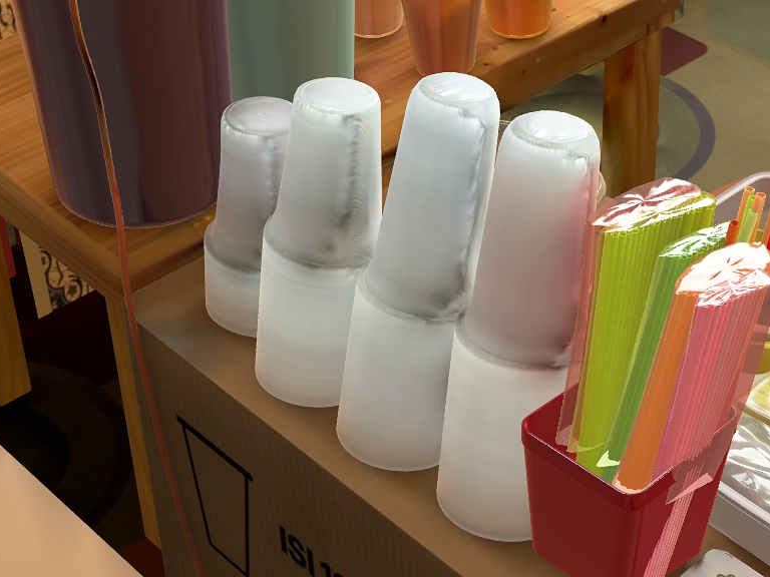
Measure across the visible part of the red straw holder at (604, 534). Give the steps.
True span ≈ 10.0 cm
Edges: (524, 453), (654, 549)
Span in pixels = √((654 - 524)² + (549 - 453)²) = 162 px
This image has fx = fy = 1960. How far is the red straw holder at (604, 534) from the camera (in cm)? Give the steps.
Distance from the camera = focal length × true span / span in pixels = 1960 × 10.0 / 162 = 121.0 cm
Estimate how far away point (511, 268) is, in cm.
120.2
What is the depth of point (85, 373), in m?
1.92
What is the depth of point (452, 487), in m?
1.29
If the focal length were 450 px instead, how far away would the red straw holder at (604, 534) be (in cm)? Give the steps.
Distance from the camera = focal length × true span / span in pixels = 450 × 10.0 / 162 = 27.8 cm
